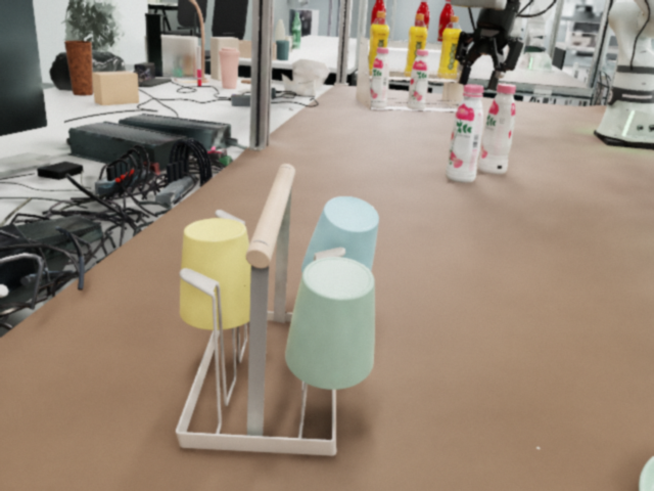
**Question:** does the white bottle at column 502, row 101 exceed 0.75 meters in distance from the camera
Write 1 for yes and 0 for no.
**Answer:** 1

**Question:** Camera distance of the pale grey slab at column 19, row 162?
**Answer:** 1.23 meters

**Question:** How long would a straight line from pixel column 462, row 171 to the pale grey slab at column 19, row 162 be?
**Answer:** 0.93 meters

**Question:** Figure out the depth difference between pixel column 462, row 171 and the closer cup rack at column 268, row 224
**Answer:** 0.81 meters

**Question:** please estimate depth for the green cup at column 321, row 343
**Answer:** 0.45 meters

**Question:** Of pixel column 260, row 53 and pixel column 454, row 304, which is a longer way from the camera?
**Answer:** pixel column 260, row 53

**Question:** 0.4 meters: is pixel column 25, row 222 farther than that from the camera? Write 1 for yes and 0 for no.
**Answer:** 1

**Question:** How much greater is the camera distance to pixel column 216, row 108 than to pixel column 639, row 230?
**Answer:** 0.85 meters

